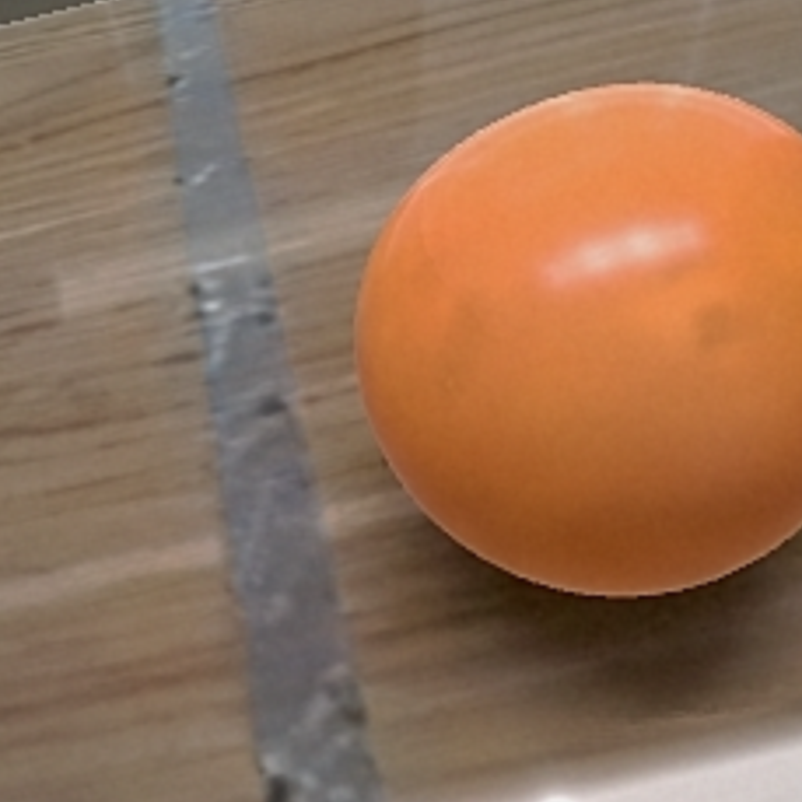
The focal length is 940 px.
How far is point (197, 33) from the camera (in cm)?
29.1
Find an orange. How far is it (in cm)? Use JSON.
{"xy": [562, 341], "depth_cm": 11.2}
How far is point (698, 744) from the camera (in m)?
0.146
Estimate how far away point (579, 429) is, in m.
0.113
